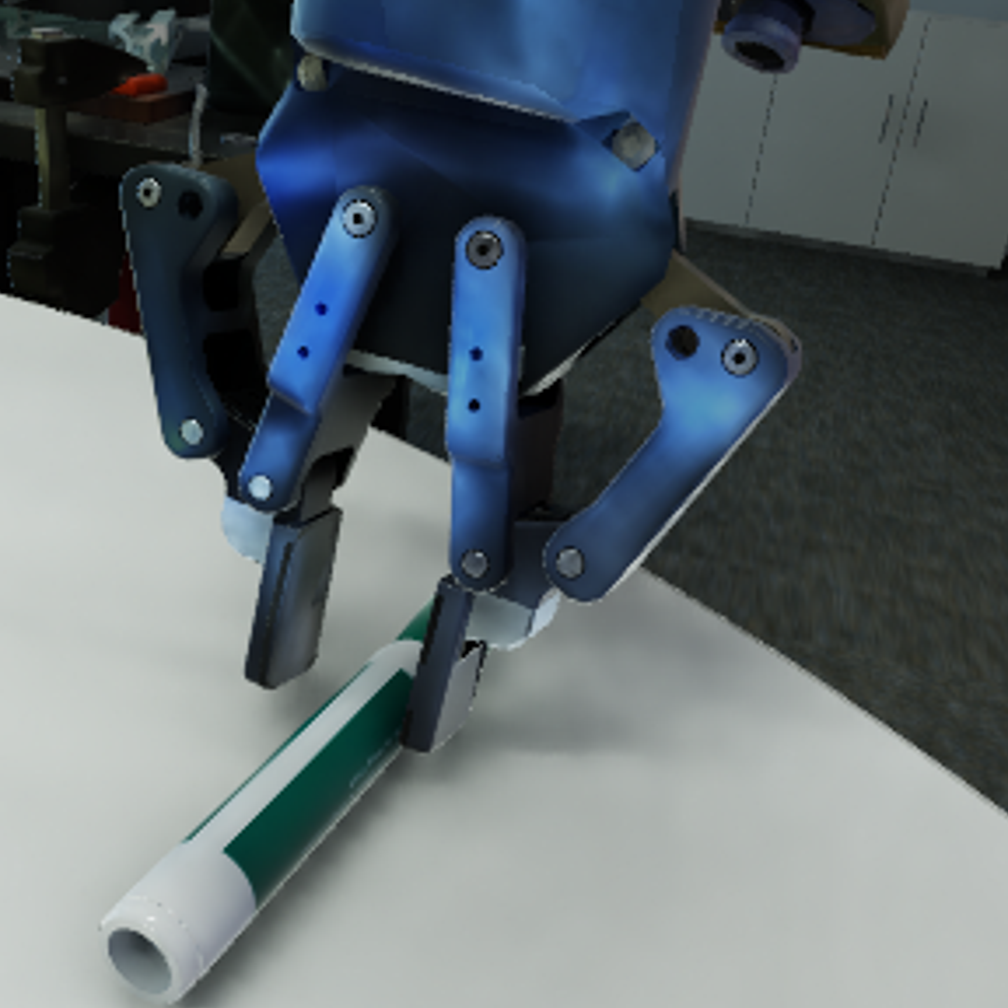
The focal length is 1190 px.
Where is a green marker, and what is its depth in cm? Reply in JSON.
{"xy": [159, 960], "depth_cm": 19.4}
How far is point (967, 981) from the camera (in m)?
0.21
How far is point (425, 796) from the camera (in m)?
0.24
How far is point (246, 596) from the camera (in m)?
0.30
